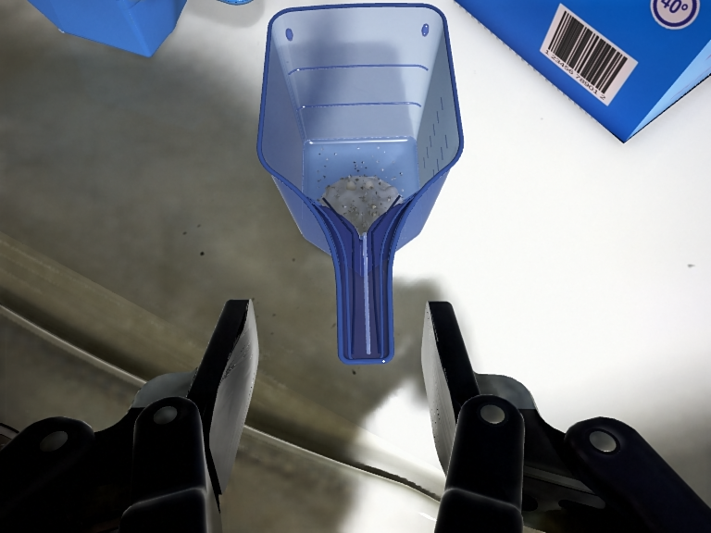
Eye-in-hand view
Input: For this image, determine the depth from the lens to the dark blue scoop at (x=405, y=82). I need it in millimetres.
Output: 207
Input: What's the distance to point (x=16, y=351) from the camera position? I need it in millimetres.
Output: 229
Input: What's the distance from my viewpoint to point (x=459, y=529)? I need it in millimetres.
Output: 69
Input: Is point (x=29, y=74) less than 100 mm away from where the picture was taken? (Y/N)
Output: N.
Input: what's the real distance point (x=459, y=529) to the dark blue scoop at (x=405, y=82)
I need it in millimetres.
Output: 178
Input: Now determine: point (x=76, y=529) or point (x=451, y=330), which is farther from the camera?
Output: point (x=451, y=330)
